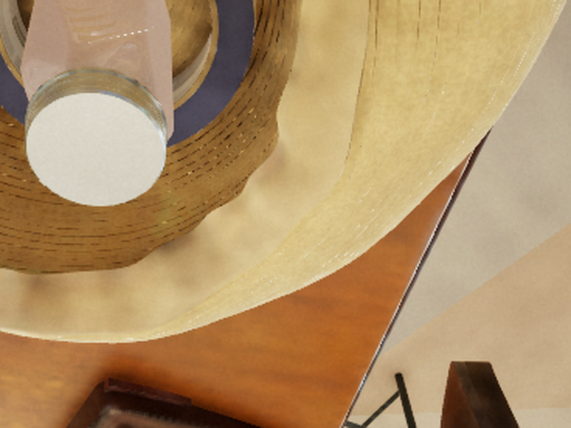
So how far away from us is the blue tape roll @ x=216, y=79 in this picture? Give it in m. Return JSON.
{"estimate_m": 0.329}
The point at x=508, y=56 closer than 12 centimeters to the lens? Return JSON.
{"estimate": false}
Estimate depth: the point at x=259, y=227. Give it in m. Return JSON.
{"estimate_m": 0.312}
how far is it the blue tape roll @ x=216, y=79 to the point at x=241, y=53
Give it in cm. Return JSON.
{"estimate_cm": 1.4}
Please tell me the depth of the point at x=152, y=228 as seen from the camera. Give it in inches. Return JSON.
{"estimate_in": 14.0}
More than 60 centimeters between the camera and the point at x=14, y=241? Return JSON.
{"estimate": false}
